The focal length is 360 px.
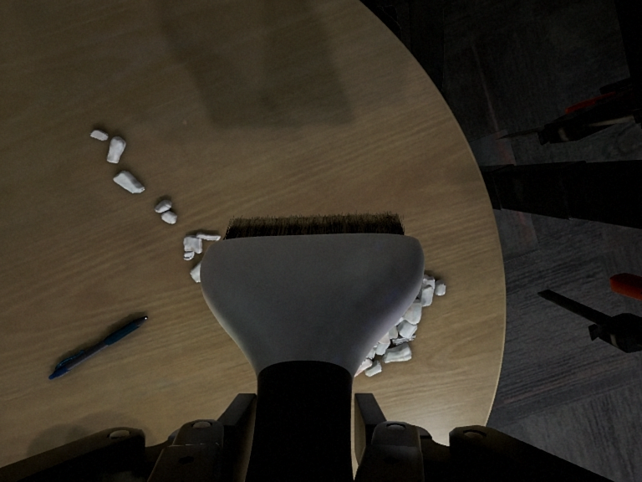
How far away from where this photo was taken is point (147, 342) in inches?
16.79

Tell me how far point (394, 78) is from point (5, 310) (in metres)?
0.51

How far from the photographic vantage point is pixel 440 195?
1.276 ft

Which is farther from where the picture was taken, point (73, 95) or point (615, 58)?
point (615, 58)

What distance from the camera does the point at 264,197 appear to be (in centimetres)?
39.3

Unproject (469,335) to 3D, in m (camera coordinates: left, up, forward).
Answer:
(-0.172, -0.110, 0.416)

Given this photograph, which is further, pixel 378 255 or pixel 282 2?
pixel 282 2

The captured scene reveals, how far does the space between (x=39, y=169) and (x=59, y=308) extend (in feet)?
0.52

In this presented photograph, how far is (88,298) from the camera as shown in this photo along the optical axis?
41.8 centimetres

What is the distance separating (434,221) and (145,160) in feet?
1.05

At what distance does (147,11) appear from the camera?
36.3cm

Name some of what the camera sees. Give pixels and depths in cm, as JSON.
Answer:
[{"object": "blue pen", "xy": [62, 370], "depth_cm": 42.3}]

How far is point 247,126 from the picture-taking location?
381mm

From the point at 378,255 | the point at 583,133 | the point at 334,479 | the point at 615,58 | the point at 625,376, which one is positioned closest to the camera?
the point at 334,479

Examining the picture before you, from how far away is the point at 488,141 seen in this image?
2.982 ft

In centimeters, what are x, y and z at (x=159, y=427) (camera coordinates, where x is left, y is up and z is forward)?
(20.0, -23.0, 44.6)

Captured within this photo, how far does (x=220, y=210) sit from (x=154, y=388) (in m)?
0.23

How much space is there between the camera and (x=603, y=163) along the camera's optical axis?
47.9cm
